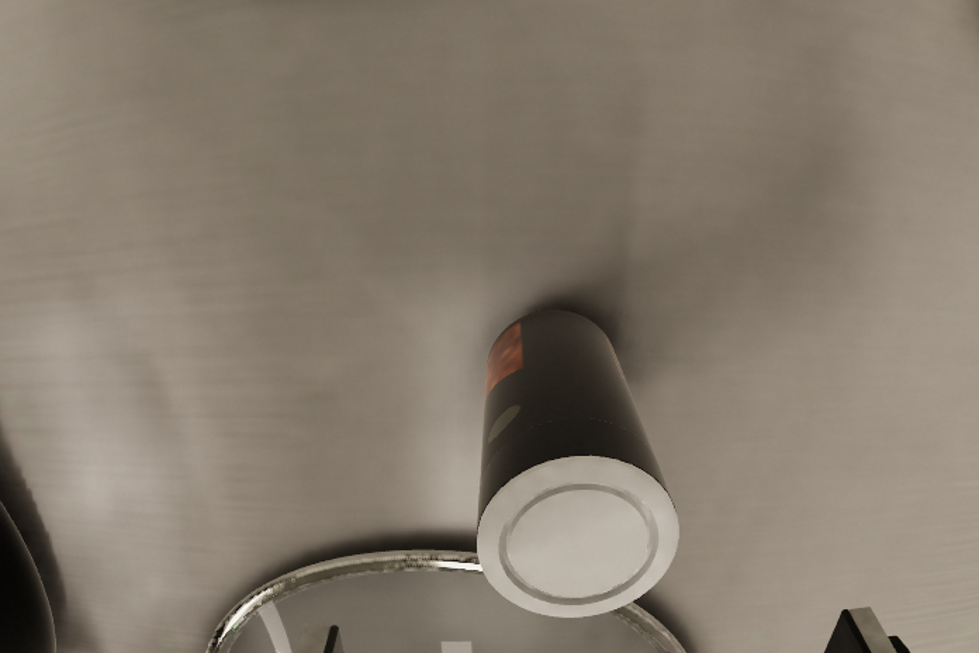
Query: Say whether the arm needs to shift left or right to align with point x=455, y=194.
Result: From the hand's current position, point x=455, y=194 is to the left.
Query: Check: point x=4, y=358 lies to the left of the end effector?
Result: yes
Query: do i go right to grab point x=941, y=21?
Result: yes
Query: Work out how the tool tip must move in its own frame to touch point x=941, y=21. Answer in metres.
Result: The hand-frame displacement from the fingertips to point x=941, y=21 is 0.12 m right, 0.13 m up and 0.10 m forward.
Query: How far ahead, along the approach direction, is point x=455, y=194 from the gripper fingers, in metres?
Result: The fingertips would come level with point x=455, y=194 after a forward move of 0.10 m.
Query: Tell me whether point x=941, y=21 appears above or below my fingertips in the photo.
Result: In the photo, point x=941, y=21 is above the fingertips.
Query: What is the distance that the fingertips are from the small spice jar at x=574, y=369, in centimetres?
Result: Straight-line range from the fingertips to the small spice jar at x=574, y=369: 6 cm.
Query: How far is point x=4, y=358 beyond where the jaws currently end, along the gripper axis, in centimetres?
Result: Looking down the gripper's axis, the fingertips are behind point x=4, y=358 by 10 cm.
